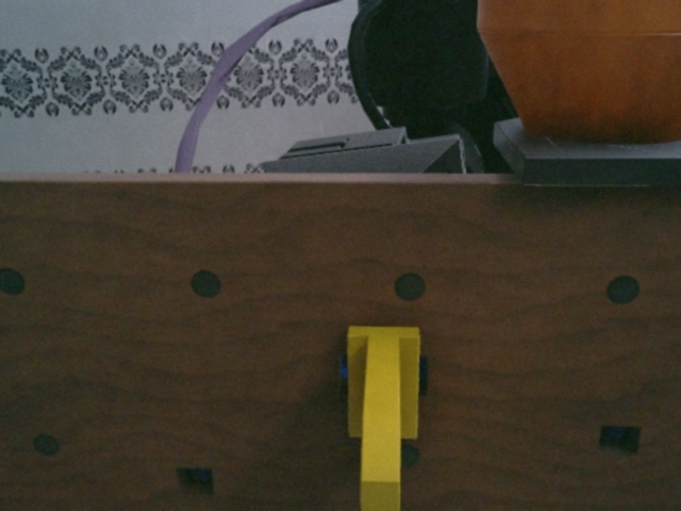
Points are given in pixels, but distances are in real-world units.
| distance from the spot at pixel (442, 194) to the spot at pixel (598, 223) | 3 centimeters |
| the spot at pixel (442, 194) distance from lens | 13 centimeters |
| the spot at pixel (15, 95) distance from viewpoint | 72 centimeters |
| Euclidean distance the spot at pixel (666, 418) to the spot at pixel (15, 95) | 73 centimeters |
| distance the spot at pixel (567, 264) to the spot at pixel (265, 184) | 6 centimeters |
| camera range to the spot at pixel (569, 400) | 14 centimeters |
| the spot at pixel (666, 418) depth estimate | 14 centimeters |
